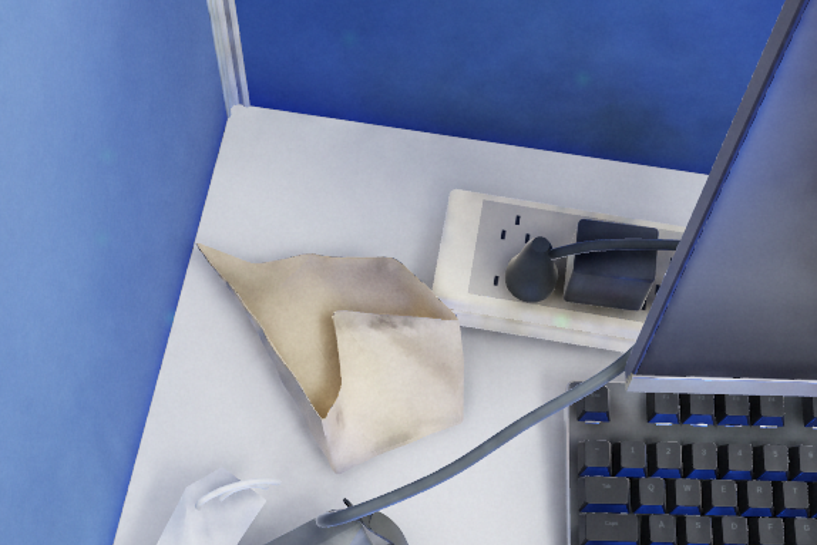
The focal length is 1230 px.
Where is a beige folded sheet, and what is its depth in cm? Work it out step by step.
Location: (369, 332)
Edges: (274, 366), (419, 278)
Size in pixels = √((419 - 274)² + (366 - 278)²) = 170 px
True size ≈ 9.2 cm
Depth = focal length · true size / size in pixels = 1230 · 9.2 / 170 = 66.6 cm
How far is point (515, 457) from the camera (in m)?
0.69
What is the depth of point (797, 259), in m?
0.47
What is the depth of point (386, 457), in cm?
68.5
